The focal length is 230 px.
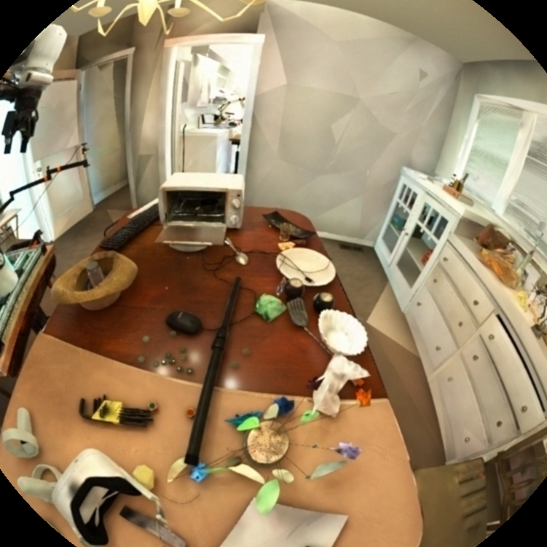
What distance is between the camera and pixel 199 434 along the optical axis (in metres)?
0.35

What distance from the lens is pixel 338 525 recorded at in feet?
0.77

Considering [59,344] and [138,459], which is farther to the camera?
[59,344]

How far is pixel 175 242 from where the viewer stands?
2.699ft

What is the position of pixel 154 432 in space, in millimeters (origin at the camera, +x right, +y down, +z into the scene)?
(-251, 331, 363)

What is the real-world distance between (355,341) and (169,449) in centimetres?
54.2

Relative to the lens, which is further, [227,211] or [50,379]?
[227,211]

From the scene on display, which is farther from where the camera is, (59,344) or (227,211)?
(227,211)

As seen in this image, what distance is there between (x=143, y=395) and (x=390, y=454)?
0.58 meters

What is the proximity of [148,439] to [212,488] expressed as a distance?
0.535 feet

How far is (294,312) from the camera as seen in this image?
657 millimetres

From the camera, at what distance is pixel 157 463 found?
1.023 ft

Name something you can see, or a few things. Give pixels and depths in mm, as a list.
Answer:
- white vr headset (104, 470): 214 mm
- side chair (430, 483): 488 mm
- black keyboard (146, 218): 981 mm
- straw hat (124, 271): 582 mm
- slotted turner (301, 321): 650 mm
- flower decoration (264, 434): 363 mm

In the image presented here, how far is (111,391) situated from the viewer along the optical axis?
0.40 metres

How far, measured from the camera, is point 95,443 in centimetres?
29.8

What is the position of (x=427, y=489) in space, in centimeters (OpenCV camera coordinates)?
(59.5, 83.5, 47.2)

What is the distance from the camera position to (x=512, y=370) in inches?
24.36

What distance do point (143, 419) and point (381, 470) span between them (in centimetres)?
52.1
